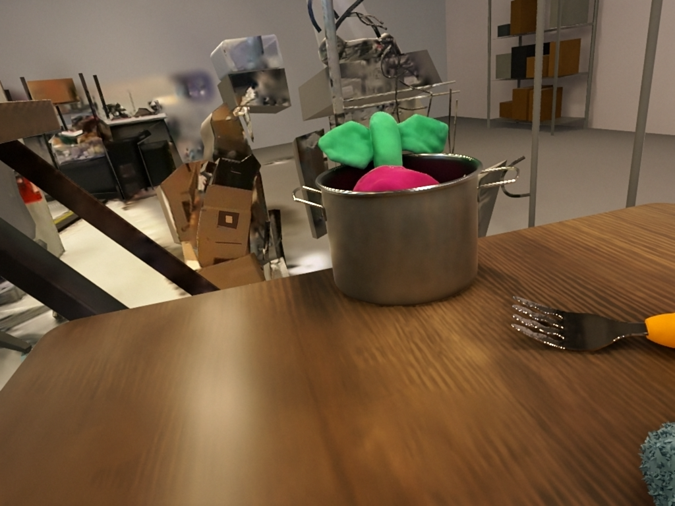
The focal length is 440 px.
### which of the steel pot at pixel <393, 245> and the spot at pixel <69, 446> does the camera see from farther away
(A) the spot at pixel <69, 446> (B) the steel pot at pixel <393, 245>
(B)

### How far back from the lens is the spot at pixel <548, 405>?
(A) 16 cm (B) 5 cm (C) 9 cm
(A)

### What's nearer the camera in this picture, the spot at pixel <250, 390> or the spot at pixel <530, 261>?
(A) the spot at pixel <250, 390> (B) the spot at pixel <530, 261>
(A)

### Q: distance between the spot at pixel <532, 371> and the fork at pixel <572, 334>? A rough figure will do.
3 cm

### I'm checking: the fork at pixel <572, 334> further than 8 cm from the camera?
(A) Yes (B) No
(A)

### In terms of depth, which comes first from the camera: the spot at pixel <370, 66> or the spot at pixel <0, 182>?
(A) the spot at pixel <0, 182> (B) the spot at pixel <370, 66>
(B)

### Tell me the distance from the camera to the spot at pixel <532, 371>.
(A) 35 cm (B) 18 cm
(B)

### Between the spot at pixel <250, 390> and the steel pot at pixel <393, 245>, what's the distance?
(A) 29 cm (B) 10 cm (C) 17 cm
(B)

